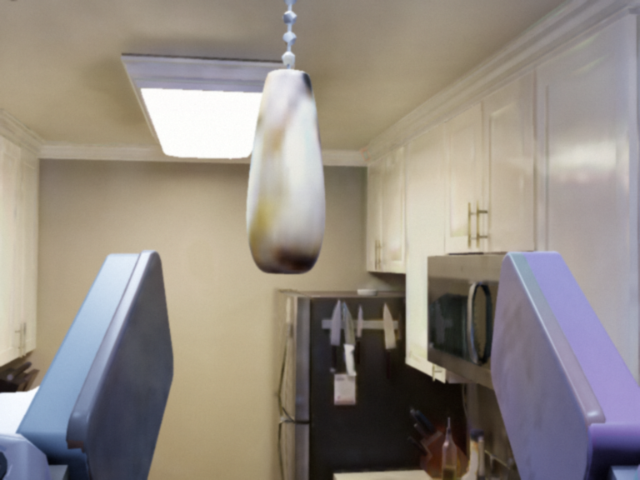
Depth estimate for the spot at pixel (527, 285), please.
I'd estimate 9.0 cm.
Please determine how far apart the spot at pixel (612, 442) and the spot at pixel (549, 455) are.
1.3 cm
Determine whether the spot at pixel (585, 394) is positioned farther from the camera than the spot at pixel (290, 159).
No.
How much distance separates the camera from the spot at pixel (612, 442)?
The spot at pixel (612, 442) sits about 6.7 cm away.
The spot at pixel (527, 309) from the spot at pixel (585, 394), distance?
I'd say 1.7 cm.
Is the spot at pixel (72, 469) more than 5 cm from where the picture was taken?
Yes.
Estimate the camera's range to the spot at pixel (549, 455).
The camera is 7.9 cm from the spot at pixel (549, 455).
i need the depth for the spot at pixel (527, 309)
About 8.8 cm from the camera.
